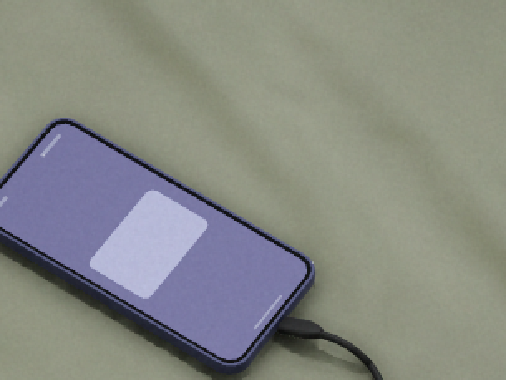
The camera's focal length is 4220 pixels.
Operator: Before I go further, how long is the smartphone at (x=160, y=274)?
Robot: About 0.5 feet.
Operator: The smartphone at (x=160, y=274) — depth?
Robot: About 7.1 feet.
